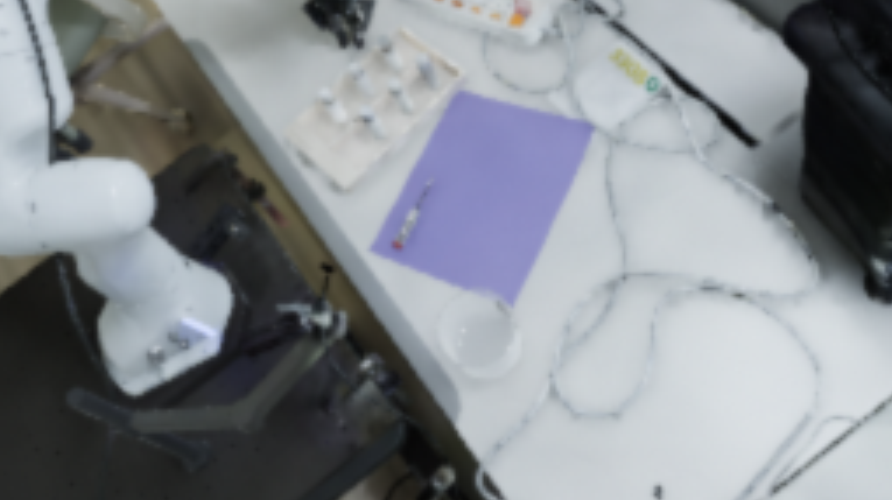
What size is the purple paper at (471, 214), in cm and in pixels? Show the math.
True span: about 31.5 cm
Edges: (439, 279), (525, 109)
Span in pixels = sqrt((525 - 439)^2 + (279 - 109)^2) = 191 px
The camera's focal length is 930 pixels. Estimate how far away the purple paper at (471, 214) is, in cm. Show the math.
Depth = focal length * true span / span in pixels = 930 * 31.5 / 191 = 153.4 cm
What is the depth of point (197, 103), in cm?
275.3
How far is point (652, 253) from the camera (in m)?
1.329
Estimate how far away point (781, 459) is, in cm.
115.2
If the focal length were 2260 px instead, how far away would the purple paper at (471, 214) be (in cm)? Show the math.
Depth = focal length * true span / span in pixels = 2260 * 31.5 / 191 = 372.7 cm
